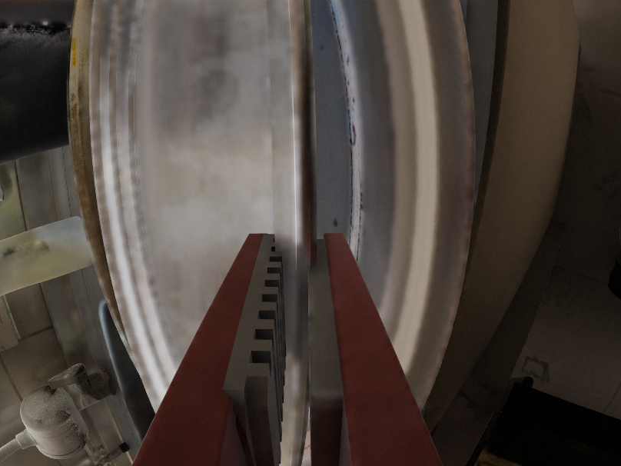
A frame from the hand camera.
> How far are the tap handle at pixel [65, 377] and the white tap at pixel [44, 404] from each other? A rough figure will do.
6 centimetres
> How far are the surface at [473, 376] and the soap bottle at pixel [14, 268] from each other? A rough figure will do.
46 centimetres
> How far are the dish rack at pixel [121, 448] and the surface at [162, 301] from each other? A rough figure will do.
60 centimetres
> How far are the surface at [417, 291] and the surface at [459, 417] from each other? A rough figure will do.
28 centimetres
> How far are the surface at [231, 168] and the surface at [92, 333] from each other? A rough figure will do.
53 centimetres
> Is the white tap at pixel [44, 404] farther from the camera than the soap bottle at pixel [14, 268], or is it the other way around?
the white tap
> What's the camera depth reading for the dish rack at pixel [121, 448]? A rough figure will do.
64 centimetres
